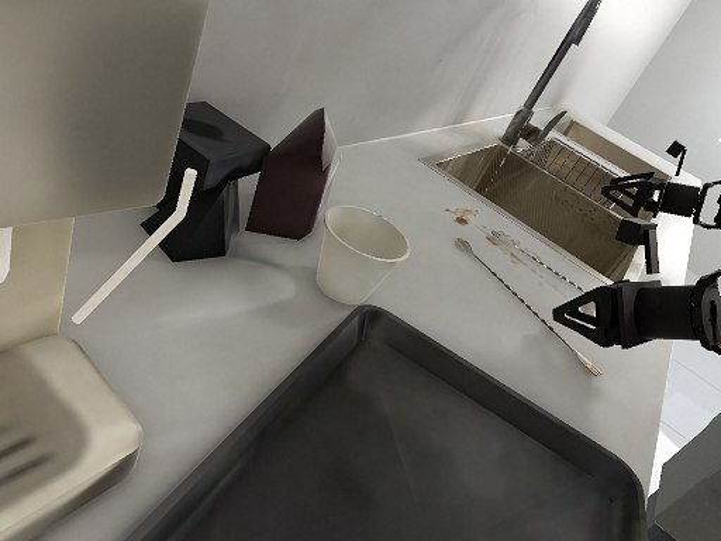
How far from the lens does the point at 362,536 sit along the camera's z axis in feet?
1.195

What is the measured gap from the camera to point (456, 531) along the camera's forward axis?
39.6cm

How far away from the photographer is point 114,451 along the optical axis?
0.315 m

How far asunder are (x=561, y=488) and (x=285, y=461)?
248mm

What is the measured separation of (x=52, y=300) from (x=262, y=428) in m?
0.160

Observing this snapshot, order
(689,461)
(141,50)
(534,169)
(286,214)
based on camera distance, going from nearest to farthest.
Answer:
(141,50) → (286,214) → (689,461) → (534,169)

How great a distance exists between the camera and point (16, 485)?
0.921ft

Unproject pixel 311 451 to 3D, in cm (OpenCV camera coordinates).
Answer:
(-3.5, 13.2, 40.1)

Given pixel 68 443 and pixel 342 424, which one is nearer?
pixel 68 443

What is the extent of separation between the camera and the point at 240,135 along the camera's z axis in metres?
0.543

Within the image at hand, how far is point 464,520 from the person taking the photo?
1.334 ft

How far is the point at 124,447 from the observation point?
1.048 ft

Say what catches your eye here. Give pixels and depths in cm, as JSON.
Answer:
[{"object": "grey gooseneck faucet", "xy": [583, 24], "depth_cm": 104.0}, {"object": "white cup", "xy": [354, 258], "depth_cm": 52.1}, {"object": "twisted spoon fork utensil", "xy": [596, 372], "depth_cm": 65.1}]

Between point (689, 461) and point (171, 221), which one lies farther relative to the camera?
point (689, 461)

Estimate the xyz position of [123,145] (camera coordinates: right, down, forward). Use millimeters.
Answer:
(-96, -51, 224)

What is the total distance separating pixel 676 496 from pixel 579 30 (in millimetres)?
831

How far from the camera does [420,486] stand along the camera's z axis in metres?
0.415

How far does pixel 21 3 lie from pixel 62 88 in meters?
0.030
